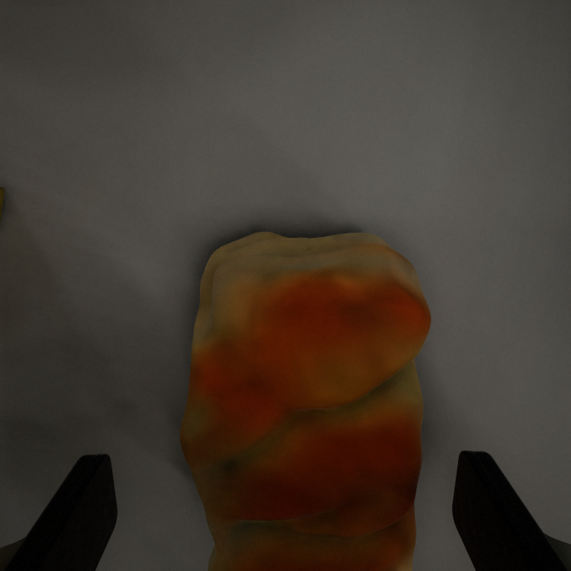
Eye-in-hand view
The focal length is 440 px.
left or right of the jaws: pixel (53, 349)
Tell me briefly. It's left for pixel (53, 349).
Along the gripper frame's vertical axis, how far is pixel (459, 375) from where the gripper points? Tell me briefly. You need 11 mm up.
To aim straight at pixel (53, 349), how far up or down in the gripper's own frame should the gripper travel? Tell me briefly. 19 mm up relative to the gripper axis.
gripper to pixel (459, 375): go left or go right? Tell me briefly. It's right for pixel (459, 375).
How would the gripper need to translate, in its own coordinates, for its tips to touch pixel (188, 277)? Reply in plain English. 29 mm left, 44 mm up and 23 mm forward from the fingertips.
